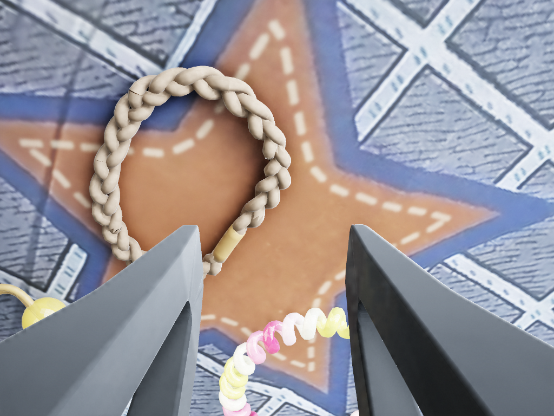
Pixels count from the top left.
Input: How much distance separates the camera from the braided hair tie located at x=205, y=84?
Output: The braided hair tie located at x=205, y=84 sits about 0.112 m away.
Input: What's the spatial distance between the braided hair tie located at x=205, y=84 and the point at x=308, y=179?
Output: Around 0.037 m, point to point.
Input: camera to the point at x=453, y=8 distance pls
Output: About 0.109 m.
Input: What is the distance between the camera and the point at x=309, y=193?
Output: It's about 0.135 m away.
